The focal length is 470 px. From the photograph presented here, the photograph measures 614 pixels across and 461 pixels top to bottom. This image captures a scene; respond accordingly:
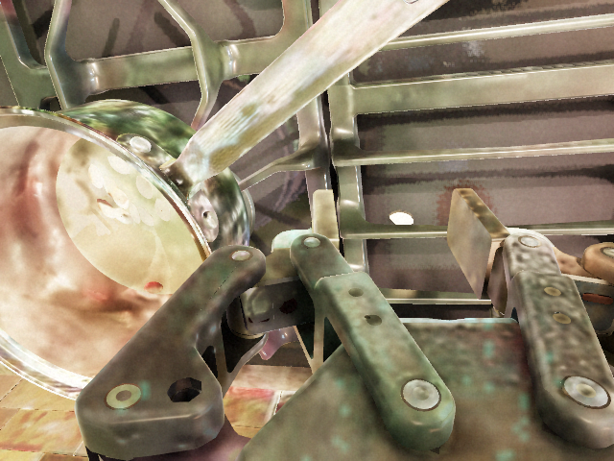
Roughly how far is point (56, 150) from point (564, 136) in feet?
1.096

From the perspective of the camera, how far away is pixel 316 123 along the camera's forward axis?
12.19 inches

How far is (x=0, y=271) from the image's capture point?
1.002ft

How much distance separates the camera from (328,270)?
0.111m

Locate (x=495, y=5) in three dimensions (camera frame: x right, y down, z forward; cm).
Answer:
(11.4, -13.6, 28.4)

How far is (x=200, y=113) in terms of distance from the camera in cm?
29.1

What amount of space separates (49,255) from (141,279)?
67mm

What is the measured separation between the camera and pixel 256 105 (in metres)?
0.193

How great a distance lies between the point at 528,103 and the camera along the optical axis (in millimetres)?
303

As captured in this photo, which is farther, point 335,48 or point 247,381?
point 247,381

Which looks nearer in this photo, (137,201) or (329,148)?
(137,201)

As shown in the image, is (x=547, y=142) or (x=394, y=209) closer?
(x=547, y=142)

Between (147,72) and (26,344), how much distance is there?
193 mm

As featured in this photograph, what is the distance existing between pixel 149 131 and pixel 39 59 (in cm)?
17.7

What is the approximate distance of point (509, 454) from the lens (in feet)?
0.230

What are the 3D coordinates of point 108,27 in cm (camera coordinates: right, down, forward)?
(-14.2, -14.6, 33.8)

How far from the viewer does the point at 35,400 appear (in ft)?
1.631

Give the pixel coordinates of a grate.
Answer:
(373, 101)
